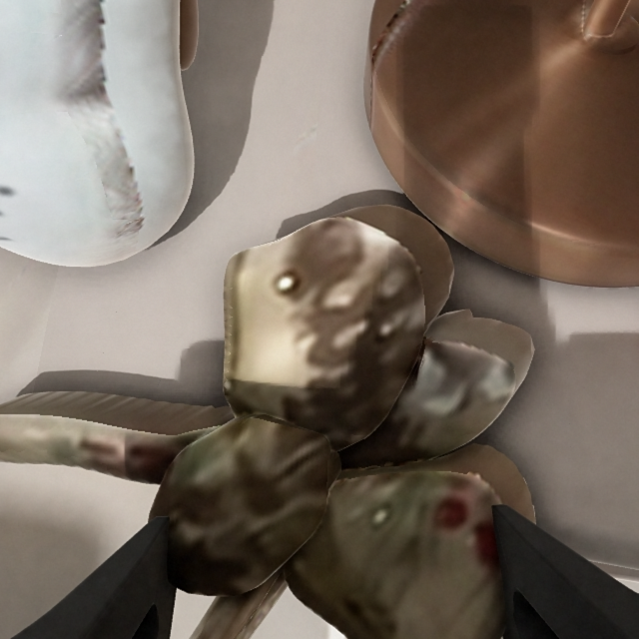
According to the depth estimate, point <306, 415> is 108mm from the camera.
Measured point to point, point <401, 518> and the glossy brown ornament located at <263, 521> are 26mm apart.
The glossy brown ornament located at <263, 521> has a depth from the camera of 101mm.
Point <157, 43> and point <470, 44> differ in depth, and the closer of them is point <157, 43>.
